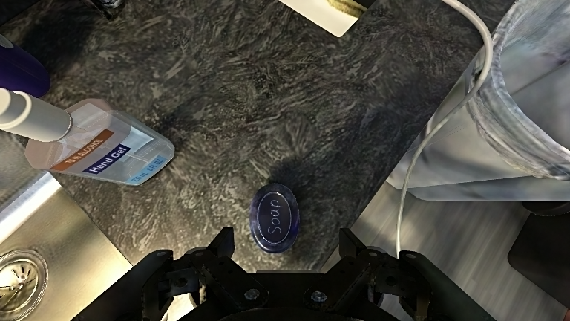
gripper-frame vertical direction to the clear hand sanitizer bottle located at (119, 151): Up.
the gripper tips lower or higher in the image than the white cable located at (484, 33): Lower.
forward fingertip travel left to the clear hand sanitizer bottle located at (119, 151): 0.018 meters.
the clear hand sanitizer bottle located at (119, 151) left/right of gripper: Left.
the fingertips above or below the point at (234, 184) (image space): Below.
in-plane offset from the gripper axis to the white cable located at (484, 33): 0.291 meters right, 0.242 meters up.
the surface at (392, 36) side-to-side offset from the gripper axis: 0.167 meters right.
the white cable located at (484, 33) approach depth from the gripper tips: 0.128 meters.
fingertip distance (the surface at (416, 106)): 0.252 meters.
